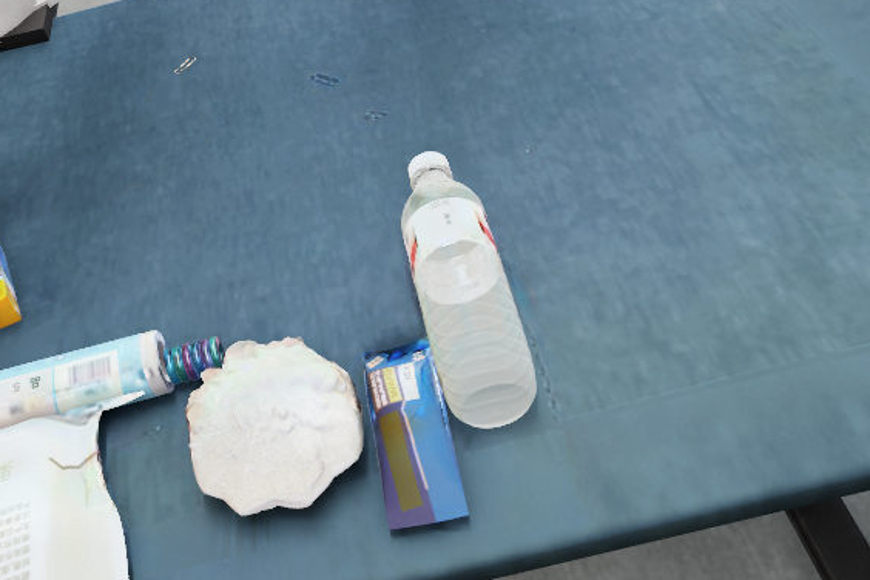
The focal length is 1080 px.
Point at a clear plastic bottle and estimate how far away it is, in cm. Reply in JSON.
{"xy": [495, 358], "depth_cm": 67.6}
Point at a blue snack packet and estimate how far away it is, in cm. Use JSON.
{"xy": [397, 426], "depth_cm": 70.3}
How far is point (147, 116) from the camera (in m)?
1.015
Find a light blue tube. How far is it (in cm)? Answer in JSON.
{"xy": [107, 374], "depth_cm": 75.4}
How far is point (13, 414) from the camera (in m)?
0.757
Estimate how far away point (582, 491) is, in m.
0.673
